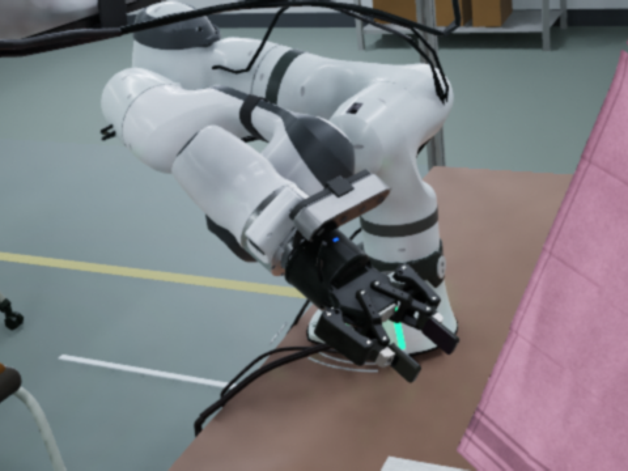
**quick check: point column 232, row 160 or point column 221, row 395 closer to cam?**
point column 232, row 160

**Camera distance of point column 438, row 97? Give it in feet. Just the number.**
4.7

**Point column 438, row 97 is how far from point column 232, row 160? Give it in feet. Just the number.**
1.5

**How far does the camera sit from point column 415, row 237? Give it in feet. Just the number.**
4.8

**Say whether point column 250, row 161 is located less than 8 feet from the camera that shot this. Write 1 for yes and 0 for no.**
1

